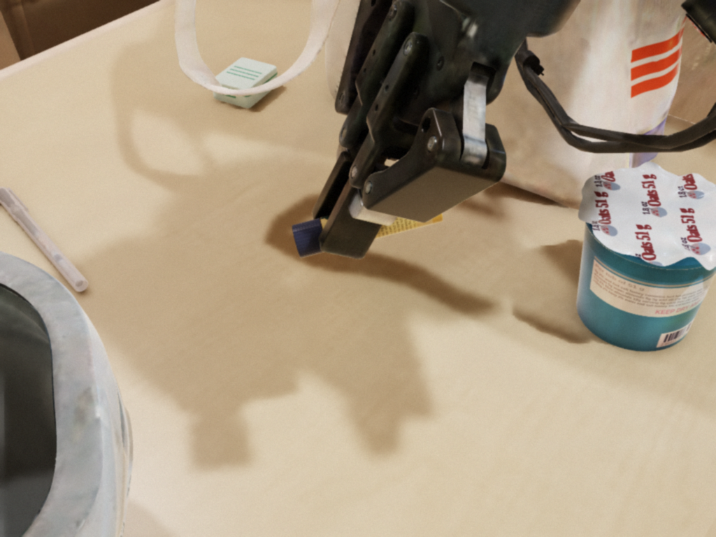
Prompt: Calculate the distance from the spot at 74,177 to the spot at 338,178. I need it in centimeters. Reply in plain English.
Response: A string stretched from the spot at 74,177 to the spot at 338,178 would measure 38.4 centimeters.

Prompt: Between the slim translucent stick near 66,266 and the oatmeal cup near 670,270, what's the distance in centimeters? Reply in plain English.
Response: The real-world distance between the slim translucent stick near 66,266 and the oatmeal cup near 670,270 is approximately 39.2 centimeters.

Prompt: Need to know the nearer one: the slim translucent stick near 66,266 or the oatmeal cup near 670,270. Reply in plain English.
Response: Of the slim translucent stick near 66,266 and the oatmeal cup near 670,270, the shallower in depth is the oatmeal cup.

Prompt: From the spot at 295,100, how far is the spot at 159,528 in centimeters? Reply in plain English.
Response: The Euclidean distance from the spot at 295,100 to the spot at 159,528 measures 43.8 centimeters.

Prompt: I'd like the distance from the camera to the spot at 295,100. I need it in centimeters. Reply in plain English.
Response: From the lens, the spot at 295,100 is about 77.2 centimeters away.

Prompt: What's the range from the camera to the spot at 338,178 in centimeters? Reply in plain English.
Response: The camera sees the spot at 338,178 at a depth of 37.2 centimeters.

